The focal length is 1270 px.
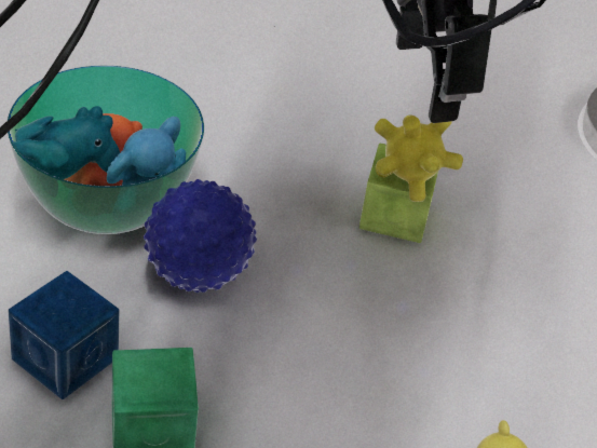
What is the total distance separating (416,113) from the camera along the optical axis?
1.190m

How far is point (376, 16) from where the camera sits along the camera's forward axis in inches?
51.24

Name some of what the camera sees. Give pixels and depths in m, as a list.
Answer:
- yellow microbe toy (405,159): 0.998 m
- dark blue cube (48,340): 0.877 m
- green cube (151,418): 0.851 m
- purple ball (189,216): 0.944 m

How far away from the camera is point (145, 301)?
0.984m

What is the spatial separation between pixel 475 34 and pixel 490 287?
0.381 metres

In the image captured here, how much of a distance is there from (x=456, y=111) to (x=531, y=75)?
1.182 feet

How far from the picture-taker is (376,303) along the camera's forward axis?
100.7cm

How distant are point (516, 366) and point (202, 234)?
262mm

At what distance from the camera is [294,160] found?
112.3 centimetres

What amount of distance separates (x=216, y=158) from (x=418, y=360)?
27.3 cm

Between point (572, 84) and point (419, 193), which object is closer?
point (419, 193)

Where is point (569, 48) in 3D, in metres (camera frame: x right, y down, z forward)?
(0.282, -0.183, 1.299)

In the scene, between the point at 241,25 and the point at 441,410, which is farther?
the point at 241,25

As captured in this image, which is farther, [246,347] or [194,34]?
[194,34]

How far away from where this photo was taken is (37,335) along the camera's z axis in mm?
883

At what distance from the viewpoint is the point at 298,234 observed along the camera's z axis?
1.055 m

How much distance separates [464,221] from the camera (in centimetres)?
108.7

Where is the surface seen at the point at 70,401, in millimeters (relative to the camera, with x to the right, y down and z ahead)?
(-160, 125, 910)
